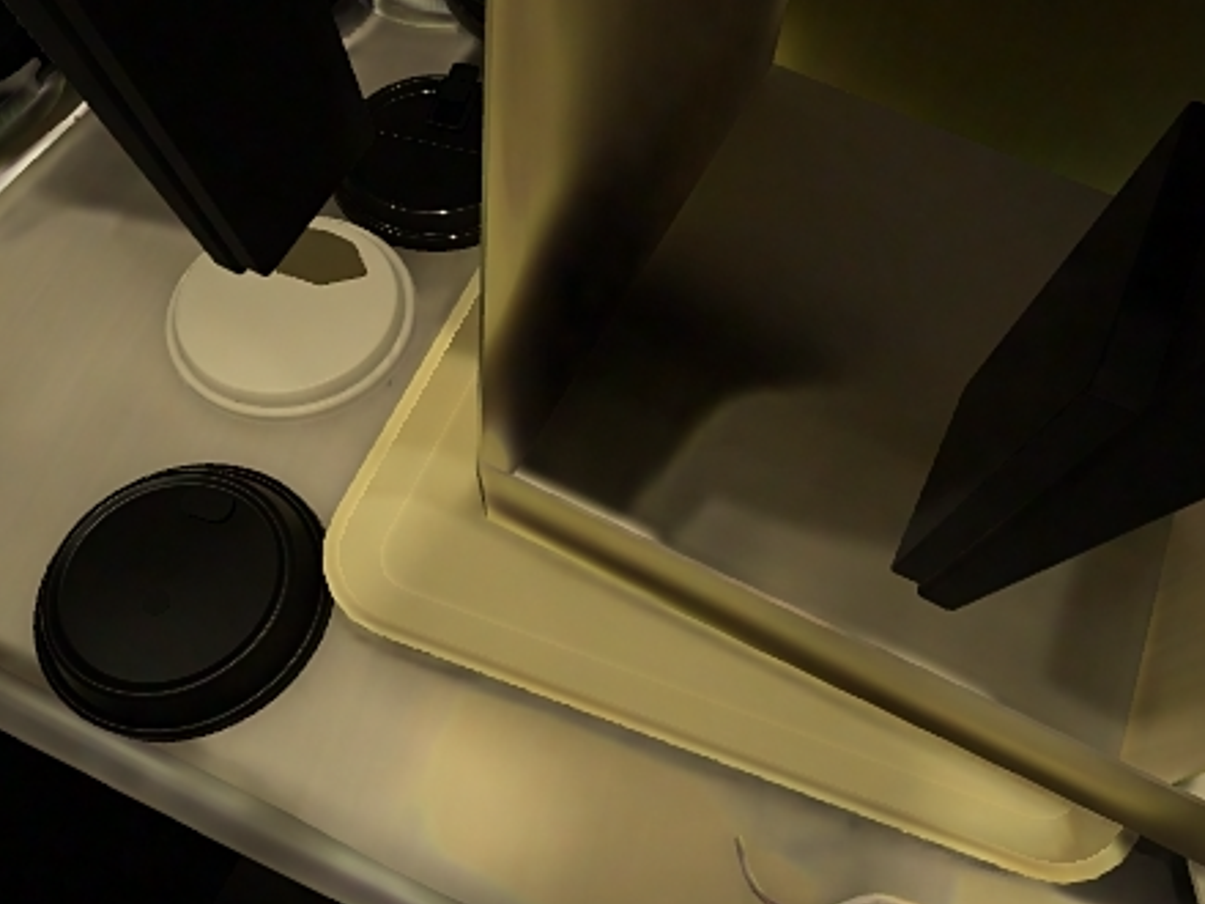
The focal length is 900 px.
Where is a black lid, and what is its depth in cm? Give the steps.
Location: (223, 576)
Edge pixels: (165, 469), (197, 736)
Size in pixels = √((197 − 165)² + (736 − 469)²) = 269 px
Physical size ≈ 8.4 cm
Depth = focal length × physical size ÷ size in pixels = 900 × 8.4 ÷ 269 = 28.1 cm
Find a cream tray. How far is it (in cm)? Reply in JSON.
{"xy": [376, 546], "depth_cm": 28.3}
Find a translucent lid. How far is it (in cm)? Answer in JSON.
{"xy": [406, 1], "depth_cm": 40.4}
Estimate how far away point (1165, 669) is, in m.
0.262
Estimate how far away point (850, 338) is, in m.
0.325
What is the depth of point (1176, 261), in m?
0.051
